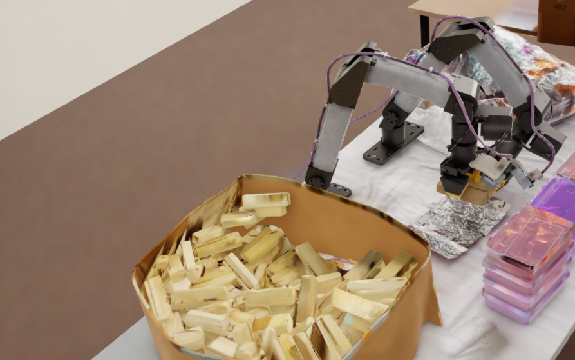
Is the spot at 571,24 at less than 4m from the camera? yes
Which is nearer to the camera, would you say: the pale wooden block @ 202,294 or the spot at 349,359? the spot at 349,359
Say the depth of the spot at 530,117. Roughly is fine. 1.8m
